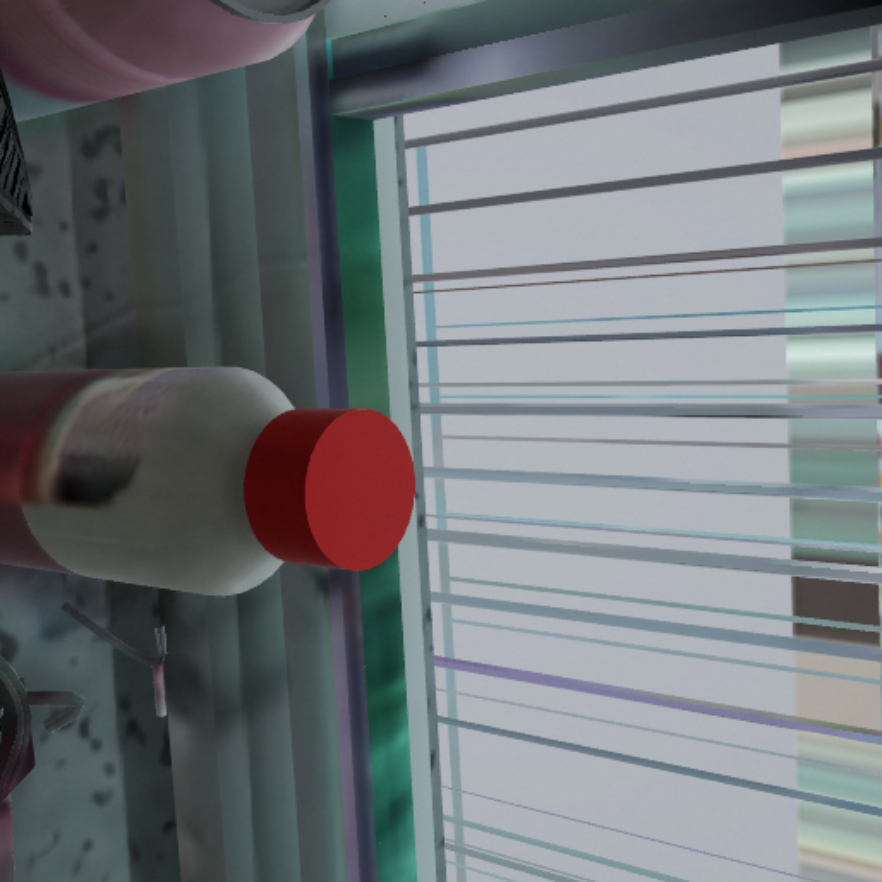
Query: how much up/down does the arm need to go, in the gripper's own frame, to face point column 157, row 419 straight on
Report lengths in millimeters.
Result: 10 millimetres up.
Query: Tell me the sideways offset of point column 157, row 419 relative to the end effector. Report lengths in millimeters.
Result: 9 millimetres to the right.
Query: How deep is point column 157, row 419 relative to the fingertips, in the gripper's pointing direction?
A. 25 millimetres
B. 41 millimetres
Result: B.
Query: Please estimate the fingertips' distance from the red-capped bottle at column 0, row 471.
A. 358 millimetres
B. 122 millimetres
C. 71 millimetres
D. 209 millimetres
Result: C.
